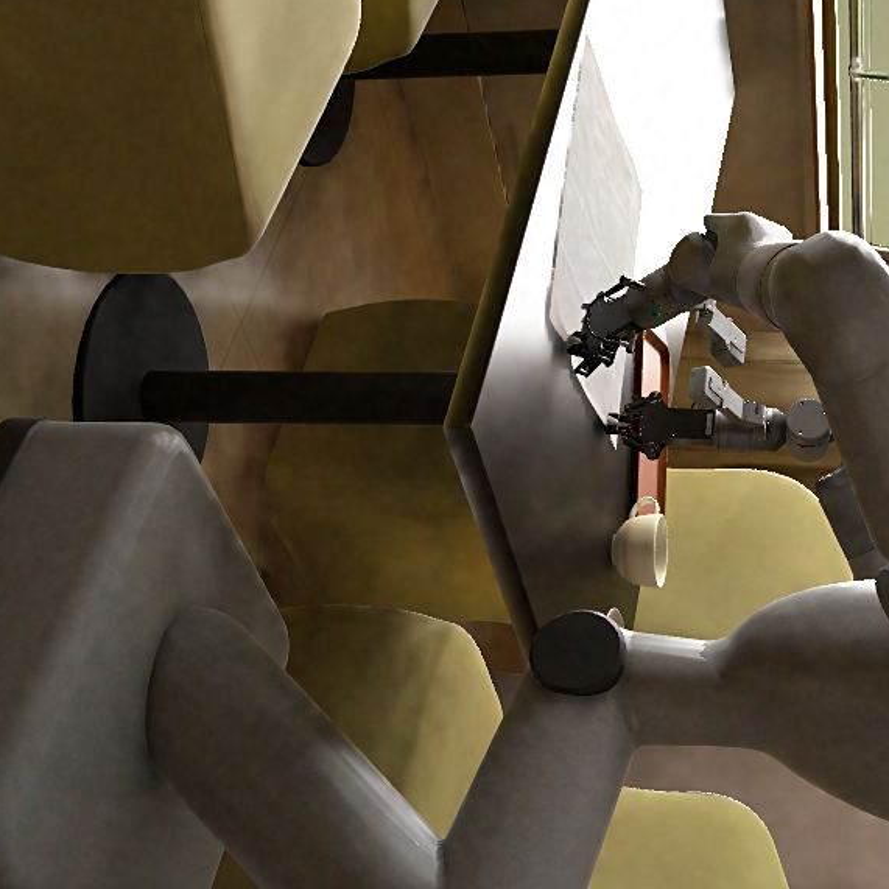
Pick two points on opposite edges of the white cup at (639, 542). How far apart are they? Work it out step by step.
Physical size ~ 12.6 cm
Opposite edges: (639, 499), (639, 585)
Size in pixels = 585 - 499 = 86 px
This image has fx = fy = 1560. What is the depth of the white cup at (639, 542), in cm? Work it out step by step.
Depth = focal length * physical size / size in pixels = 1560 * 12.6 / 86 = 228.6 cm
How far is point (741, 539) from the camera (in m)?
2.981
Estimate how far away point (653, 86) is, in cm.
242.2
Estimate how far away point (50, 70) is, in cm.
156.9
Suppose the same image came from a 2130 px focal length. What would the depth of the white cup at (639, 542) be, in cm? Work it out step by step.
Depth = focal length * physical size / size in pixels = 2130 * 12.6 / 86 = 312.1 cm
